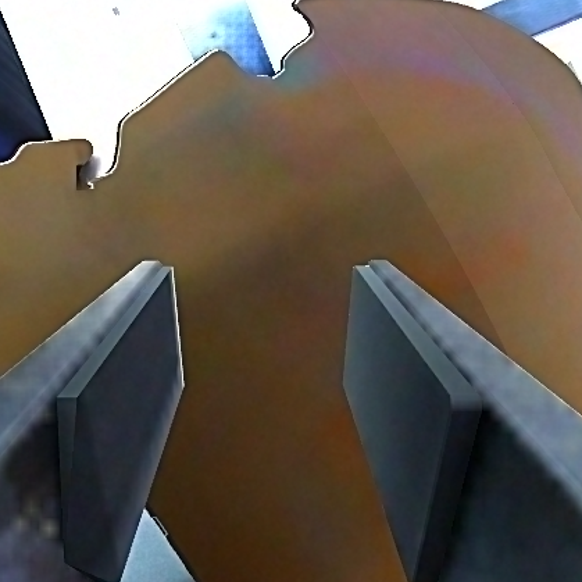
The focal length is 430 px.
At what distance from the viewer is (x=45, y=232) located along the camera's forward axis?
0.274 m

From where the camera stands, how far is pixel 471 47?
0.307m

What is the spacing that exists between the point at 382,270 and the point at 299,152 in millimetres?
210

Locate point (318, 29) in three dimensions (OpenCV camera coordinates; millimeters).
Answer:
(12, -161, 315)

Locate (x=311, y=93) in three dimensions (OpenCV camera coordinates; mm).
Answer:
(8, -116, 299)

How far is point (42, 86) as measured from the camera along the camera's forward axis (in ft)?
1.057

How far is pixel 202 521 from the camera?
244mm

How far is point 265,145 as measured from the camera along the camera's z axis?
0.925 feet

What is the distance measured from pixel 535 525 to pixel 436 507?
0.047 ft

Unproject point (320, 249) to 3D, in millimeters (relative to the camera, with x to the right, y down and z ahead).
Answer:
(12, -17, 254)

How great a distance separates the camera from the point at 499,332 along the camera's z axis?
0.232 meters

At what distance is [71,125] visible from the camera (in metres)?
0.316

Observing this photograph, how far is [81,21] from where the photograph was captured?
0.336 metres

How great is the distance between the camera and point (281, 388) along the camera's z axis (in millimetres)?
240
